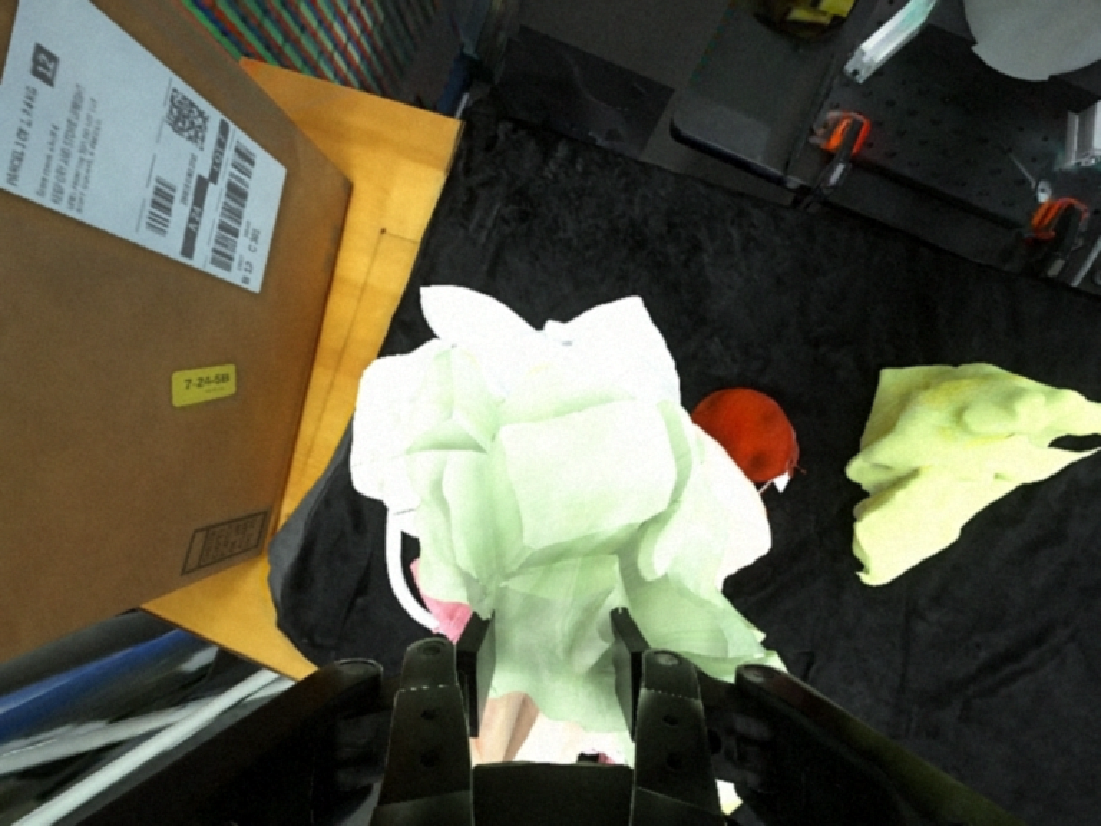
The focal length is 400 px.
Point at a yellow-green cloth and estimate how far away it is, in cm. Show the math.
Location: (941, 452)
Opposite edges: (901, 368), (988, 504)
Size in the image = √((988 - 901)² + (504 - 368)²) = 161 px
Physical size ≈ 13.2 cm
Depth = focal length · physical size / size in the image = 400 · 13.2 / 161 = 32.8 cm
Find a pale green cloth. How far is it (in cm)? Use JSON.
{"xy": [611, 496], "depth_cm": 13.7}
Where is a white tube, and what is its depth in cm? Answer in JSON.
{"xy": [159, 719], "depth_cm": 79.2}
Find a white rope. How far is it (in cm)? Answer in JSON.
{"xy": [393, 575], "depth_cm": 37.6}
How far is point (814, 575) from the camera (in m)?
0.36
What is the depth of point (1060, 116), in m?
0.42
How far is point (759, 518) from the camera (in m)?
0.31
